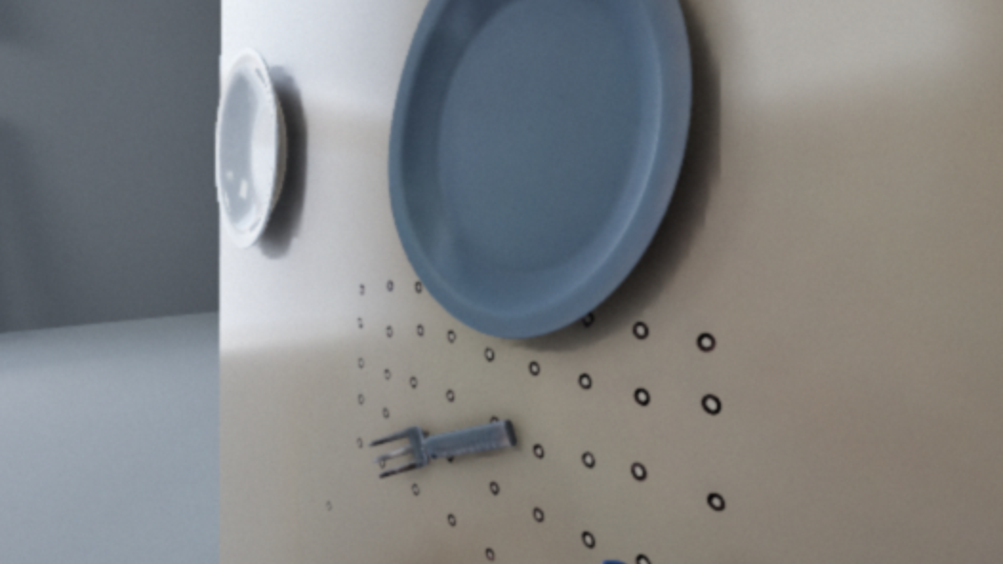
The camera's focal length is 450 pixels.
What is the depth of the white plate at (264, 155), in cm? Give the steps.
True size ≈ 16.5 cm
Edges: (250, 47), (250, 247)
Size in the image = 247 − 47 = 200 px
Distance = focal length × true size / size in the image = 450 × 16.5 / 200 = 37.1 cm
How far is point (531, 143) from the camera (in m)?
0.189
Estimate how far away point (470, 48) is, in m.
0.215
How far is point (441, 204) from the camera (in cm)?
23.1
